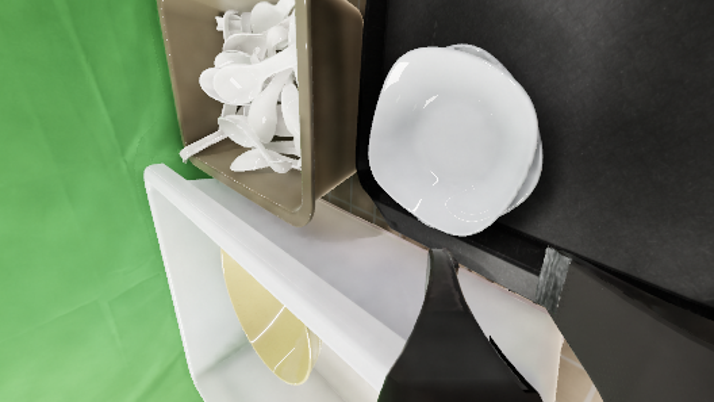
1. Give me the in-plane correction for aiming the gripper at the point at (x=552, y=64). In millimetres, please.
Right: 67mm; up: 77mm
2. Out of the white bowl located at (x=445, y=148) and the white spoon located at (x=235, y=133), which is closer to the end effector?
The white bowl
3. What is the remaining forward travel for the fingers to reach the point at (x=676, y=173) in millimetres?
Approximately 58mm
4. Is the gripper more to the left than the point at (x=676, y=173) is?
Yes
5. How far must the jaws travel forward to reach the level of the point at (x=552, y=64) in millimetres?
Approximately 108mm
